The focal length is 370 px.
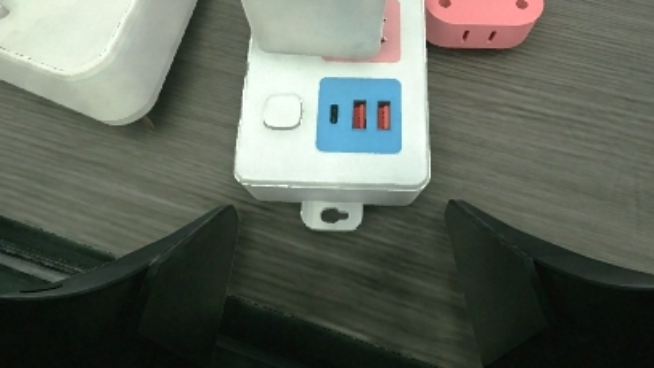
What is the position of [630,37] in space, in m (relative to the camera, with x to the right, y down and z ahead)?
(0.161, -0.077, 0.192)

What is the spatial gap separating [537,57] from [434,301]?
137 millimetres

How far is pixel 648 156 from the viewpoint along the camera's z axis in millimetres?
172

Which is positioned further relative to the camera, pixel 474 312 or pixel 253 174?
pixel 253 174

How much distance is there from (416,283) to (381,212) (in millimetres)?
34

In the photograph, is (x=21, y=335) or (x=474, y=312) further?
(x=474, y=312)

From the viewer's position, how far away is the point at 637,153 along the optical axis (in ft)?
0.565

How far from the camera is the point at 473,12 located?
0.172 m

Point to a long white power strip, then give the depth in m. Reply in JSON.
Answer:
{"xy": [290, 100], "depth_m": 0.152}

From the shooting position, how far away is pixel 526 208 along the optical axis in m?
0.167

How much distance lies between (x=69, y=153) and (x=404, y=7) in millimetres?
174

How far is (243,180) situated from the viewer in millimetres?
146

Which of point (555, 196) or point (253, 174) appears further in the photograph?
point (555, 196)

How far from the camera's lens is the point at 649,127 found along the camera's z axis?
6.93 inches

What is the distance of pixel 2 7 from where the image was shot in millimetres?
158

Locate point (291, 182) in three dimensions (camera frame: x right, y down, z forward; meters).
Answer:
(-0.013, 0.000, 0.144)

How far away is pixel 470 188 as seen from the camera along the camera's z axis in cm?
17.1

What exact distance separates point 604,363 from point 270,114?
12.7 centimetres
